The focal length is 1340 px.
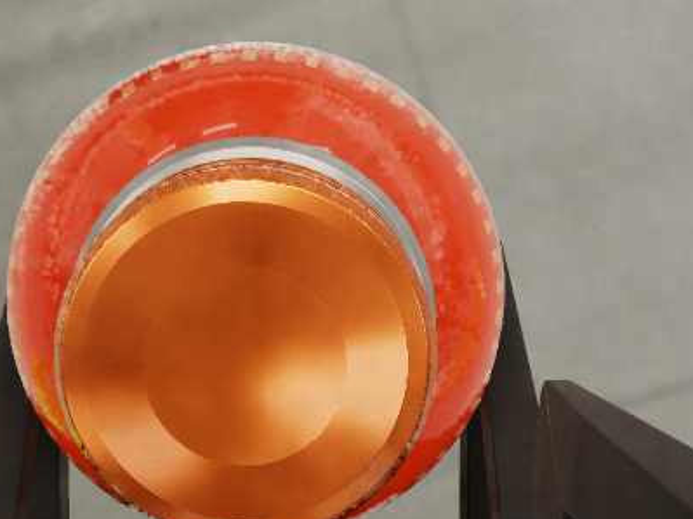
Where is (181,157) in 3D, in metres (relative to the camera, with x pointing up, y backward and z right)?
(0.012, -0.153, -0.019)

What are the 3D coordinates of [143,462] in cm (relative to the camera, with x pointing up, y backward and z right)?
(-2.0, -13.1, -2.0)

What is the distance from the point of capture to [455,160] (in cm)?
16.8

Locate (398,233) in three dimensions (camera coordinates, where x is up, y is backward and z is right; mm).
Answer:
(3, -155, 6)

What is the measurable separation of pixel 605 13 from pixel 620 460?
1.584 feet

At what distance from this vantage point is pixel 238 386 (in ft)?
0.426

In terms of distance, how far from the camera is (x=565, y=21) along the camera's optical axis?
1.850 feet

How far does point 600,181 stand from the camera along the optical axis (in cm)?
55.9

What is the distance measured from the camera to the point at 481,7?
56.3 centimetres

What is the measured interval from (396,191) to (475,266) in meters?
0.014

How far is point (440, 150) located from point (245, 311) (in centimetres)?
4.6

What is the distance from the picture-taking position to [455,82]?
22.04 inches

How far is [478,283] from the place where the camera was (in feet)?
0.537

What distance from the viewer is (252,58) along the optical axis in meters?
0.164

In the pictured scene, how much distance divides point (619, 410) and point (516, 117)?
1.473ft

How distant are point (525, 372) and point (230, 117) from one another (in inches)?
2.44

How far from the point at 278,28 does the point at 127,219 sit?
439 millimetres

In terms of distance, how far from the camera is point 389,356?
0.431ft
